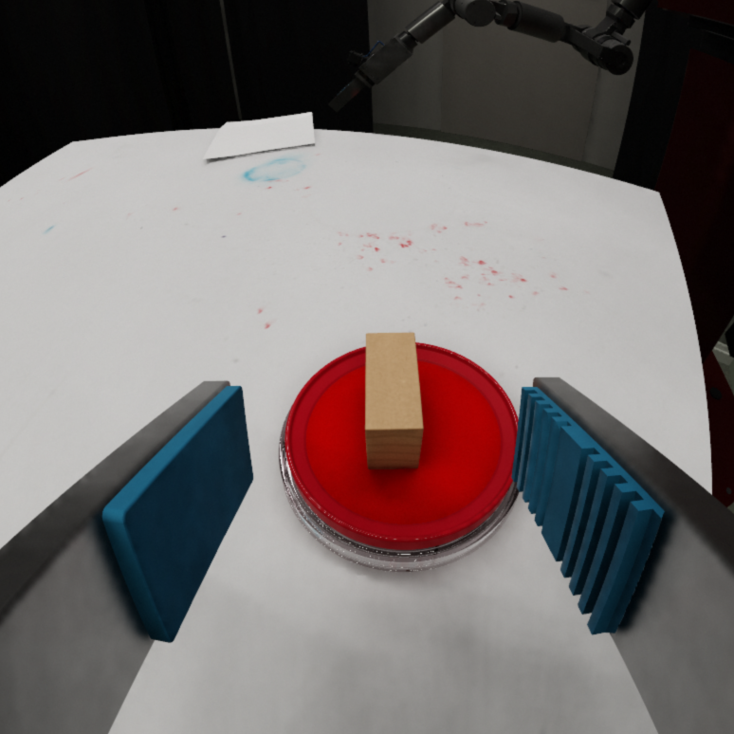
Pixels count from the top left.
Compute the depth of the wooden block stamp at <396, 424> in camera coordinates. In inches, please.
4.3 in
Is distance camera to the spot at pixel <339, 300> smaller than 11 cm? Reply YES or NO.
NO
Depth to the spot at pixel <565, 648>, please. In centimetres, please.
9.6 cm
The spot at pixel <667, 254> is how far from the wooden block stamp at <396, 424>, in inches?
9.2 in
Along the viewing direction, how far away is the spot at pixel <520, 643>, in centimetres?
10.0 cm
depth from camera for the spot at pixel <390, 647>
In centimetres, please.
10.2 cm
